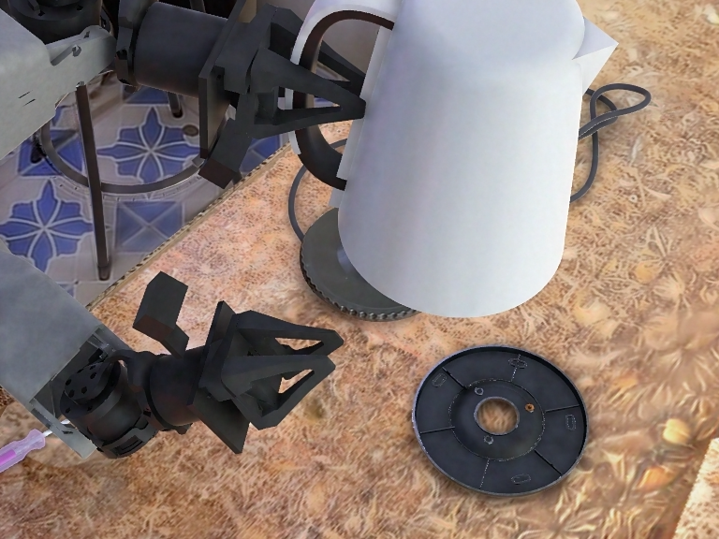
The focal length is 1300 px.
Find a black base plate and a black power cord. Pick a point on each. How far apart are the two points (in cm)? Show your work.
Black base plate: pixel (491, 472), depth: about 118.2 cm
Black power cord: pixel (602, 120), depth: about 141.6 cm
Difference across the image: about 37.5 cm
Depth difference = 141.6 - 118.2 = 23.4 cm
Straight-line distance = sqrt(difference across the image^2 + depth difference^2) = sqrt(37.5^2 + 23.4^2) = 44.2 cm
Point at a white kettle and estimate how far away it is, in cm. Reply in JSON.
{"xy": [472, 101], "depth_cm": 76.3}
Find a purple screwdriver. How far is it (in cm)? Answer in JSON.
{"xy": [11, 458], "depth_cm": 116.5}
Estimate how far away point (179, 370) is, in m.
1.003
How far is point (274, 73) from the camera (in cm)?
83.2
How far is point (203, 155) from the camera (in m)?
0.941
